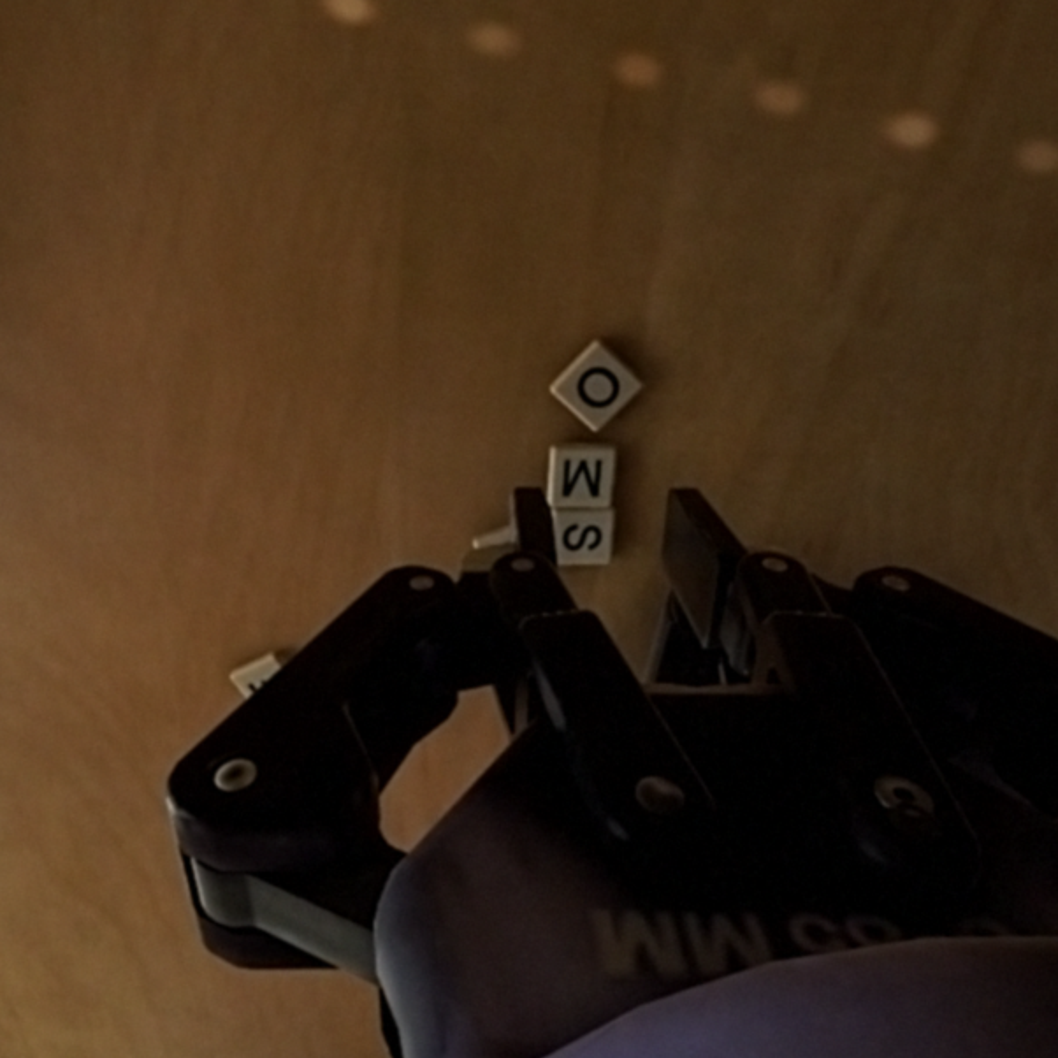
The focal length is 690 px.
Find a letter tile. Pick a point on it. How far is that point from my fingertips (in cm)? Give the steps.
Where the fingertips would meet: pixel (603, 522), depth ≈ 17.0 cm
Letter tile: pixel (600, 378), depth ≈ 18.5 cm
Forward = object depth − fingertip depth = 18.5 − 17.0 = 1.5 cm
Right of the fingertips ≈ 0.3 cm
Down from the fingertips ≈ -3.8 cm
Straight-line distance = √(forward² + right² + down²) = √(1.5² + 0.3² + (-3.8)²) = 4.1 cm
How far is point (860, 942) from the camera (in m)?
0.063
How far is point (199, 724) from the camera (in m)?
0.242
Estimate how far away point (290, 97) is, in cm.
16.3
